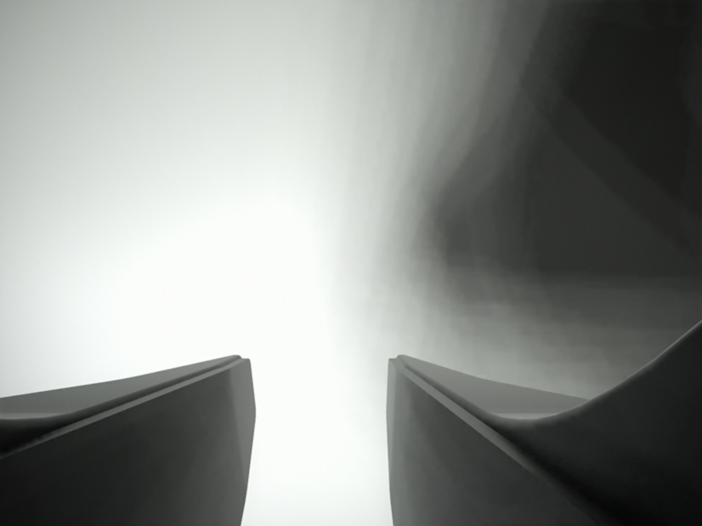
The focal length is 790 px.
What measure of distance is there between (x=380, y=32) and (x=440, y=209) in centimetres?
4.3

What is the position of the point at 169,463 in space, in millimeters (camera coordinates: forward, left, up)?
(65, 15, -16)

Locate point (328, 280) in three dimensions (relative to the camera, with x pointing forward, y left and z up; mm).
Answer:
(187, 5, -4)

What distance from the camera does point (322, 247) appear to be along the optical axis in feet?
0.613

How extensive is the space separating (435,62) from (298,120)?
0.034 metres

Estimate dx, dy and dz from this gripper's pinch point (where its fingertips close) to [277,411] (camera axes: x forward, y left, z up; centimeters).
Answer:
(8.1, 1.3, -1.9)

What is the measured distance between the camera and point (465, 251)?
18.5 cm

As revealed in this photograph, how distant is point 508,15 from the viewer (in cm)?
17.9

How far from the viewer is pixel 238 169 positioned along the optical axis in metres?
0.186

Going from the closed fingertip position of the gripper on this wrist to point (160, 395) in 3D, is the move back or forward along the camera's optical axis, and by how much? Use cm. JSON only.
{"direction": "back", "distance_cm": 4.8}

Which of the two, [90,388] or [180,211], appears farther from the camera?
[180,211]

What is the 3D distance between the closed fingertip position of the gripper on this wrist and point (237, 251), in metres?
0.083

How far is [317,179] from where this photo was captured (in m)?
0.185

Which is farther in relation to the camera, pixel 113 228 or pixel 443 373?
pixel 113 228

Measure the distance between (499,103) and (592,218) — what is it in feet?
0.111

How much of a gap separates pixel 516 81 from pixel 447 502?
0.141m

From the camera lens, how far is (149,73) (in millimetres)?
185

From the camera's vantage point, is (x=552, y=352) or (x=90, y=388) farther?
(x=552, y=352)

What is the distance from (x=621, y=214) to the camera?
182 mm

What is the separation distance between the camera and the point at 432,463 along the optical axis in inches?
2.46

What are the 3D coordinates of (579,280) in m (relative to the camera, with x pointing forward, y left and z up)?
(0.184, -0.053, -0.004)

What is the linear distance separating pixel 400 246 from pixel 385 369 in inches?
1.16

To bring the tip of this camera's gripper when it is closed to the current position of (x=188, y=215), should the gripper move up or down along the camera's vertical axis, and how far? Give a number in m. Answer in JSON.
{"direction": "up", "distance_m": 0.028}

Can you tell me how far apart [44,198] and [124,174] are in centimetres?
2.0

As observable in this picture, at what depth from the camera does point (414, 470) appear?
75 millimetres
